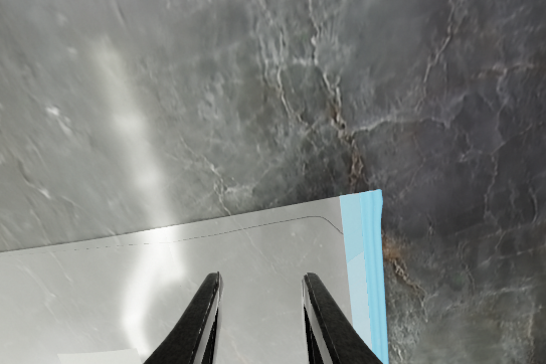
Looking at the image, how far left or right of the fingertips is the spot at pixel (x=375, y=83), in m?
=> 0.045 metres right
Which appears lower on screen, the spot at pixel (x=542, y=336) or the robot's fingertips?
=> the spot at pixel (x=542, y=336)
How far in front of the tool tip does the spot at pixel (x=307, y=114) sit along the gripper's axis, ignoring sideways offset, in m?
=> 0.041 metres
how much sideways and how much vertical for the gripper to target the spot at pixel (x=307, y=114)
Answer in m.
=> 0.019 metres right, 0.060 metres up
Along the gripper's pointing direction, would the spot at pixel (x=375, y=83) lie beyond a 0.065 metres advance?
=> no
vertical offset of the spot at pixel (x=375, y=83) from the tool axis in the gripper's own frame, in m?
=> 0.072 metres up
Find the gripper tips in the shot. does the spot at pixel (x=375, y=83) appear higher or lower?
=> higher
